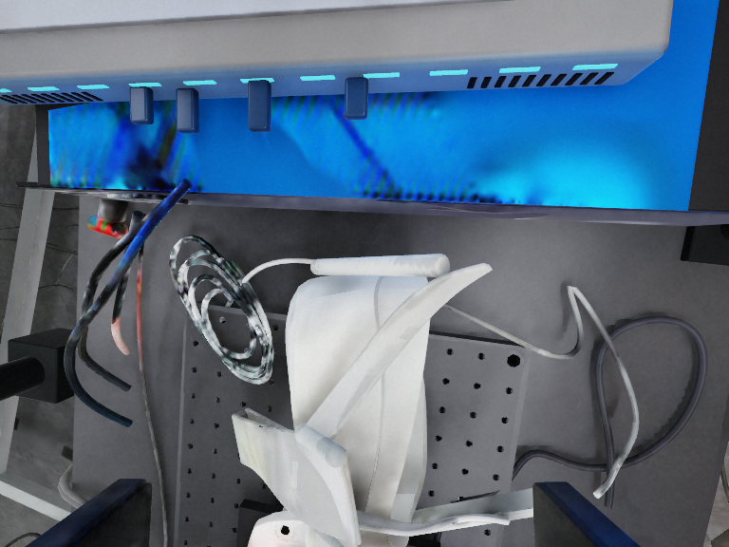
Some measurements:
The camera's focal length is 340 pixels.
(1) Point column 425, row 31, point column 0, row 58: which is nearer to the fingertips? Tell me briefly.
Solution: It would be point column 425, row 31.
(2) Relative to the gripper, how far over to the left or right is point column 616, row 274, in cm? Tell me briefly.
Solution: Around 20.5 centimeters to the right.
(3) What forward distance along the approach axis separates the fingertips from point column 616, row 274, in cm? Tell me briefly.
Solution: I'd say 17.5 centimeters.
(4) Up or down from the gripper's aim in the wrist cam: how far to point column 616, row 274, in cm? Tell me briefly.
Solution: Point column 616, row 274 is 7.3 centimeters up.
